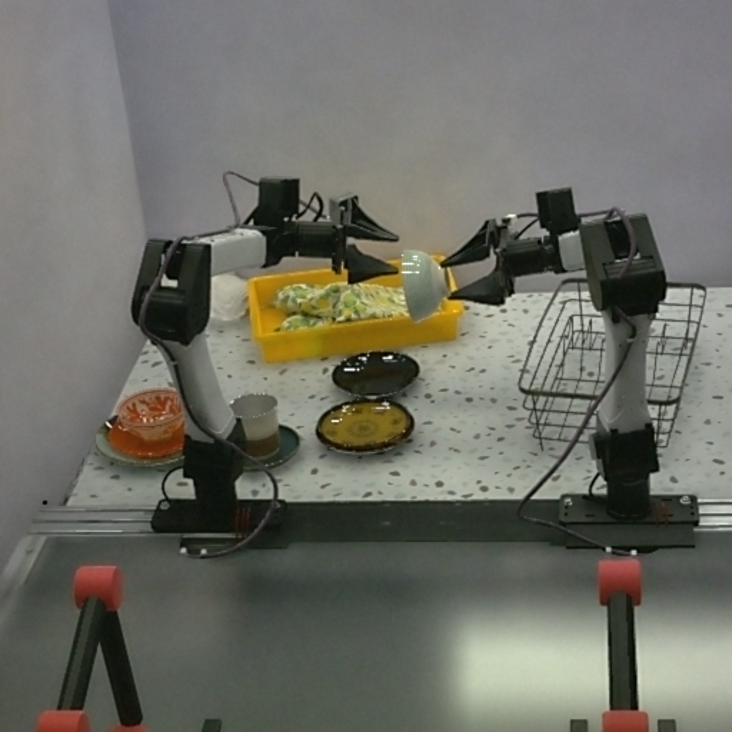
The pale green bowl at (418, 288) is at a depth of 251 cm.
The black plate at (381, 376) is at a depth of 286 cm.
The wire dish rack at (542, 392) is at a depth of 254 cm.
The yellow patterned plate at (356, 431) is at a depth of 270 cm.
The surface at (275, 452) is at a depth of 266 cm.
